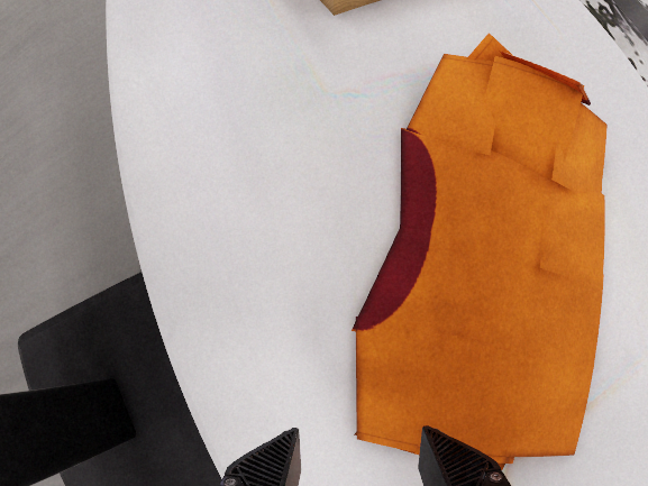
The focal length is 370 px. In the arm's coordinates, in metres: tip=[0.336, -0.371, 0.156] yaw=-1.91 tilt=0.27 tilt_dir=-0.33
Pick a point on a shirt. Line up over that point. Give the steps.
Shirt: at (438, 348)
Where the gripper would land: (355, 408)
Error right in the image ~ 0.058 m
Error up in the image ~ 0.044 m
Image right, in the arm's axes = (cos(yaw), sin(yaw)) = (cos(-1.91), sin(-1.91)) = (-0.333, -0.943)
Image up, in the arm's axes = (-sin(yaw), cos(yaw)) = (0.943, -0.333)
Move = error right * image right + error up * image up = 0.058 * (-0.333, -0.943) + 0.044 * (0.943, -0.333) = (0.022, -0.069) m
Goal = tip + move = (0.336, -0.371) + (0.022, -0.069) = (0.358, -0.440) m
Length of the move = sqrt(0.022**2 + (-0.069)**2) = 0.072 m
Lined up already (within 0.02 m)? 0.072 >= 0.02, so no
